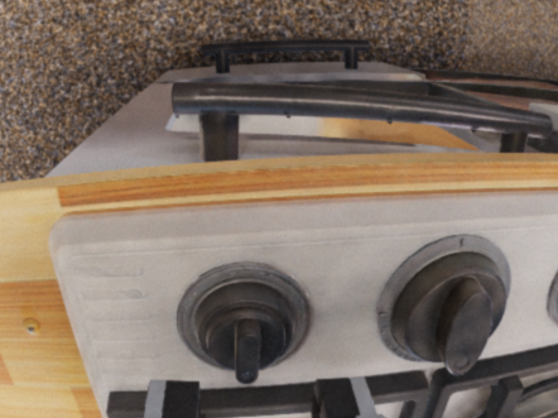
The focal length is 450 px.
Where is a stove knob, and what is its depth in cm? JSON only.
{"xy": [263, 317], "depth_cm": 14.2}
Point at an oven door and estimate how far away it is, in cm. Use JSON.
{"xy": [240, 75], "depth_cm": 46.8}
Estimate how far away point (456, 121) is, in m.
0.19
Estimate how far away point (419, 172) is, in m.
0.15
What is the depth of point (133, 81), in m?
0.63
